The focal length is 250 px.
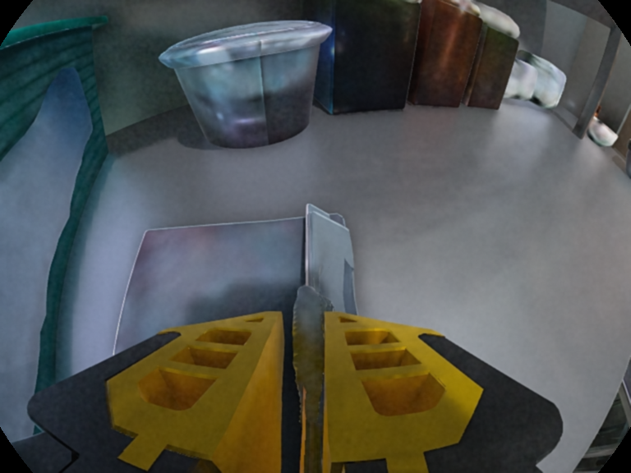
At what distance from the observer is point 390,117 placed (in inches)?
9.19

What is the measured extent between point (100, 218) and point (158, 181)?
2.20 inches

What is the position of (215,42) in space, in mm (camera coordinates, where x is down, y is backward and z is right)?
(-117, -113, -60)

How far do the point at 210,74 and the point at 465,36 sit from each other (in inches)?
10.98

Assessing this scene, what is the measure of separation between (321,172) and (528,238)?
158 mm

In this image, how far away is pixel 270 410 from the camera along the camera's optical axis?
0.045m

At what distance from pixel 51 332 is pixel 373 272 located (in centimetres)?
19.0

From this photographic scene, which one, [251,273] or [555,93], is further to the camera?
[555,93]

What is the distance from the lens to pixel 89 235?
134 millimetres

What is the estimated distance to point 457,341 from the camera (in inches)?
3.85

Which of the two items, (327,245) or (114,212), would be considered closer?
(327,245)

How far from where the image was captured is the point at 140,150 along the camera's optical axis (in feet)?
0.661

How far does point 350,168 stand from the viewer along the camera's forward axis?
0.174m

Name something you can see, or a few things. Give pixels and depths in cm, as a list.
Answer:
- tub (229, 70): 13.1 cm

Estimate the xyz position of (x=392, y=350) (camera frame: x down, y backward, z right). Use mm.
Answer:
(21, -43, 14)

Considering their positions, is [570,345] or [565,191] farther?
[565,191]

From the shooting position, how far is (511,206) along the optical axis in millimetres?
156

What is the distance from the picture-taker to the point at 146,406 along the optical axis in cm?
2.1
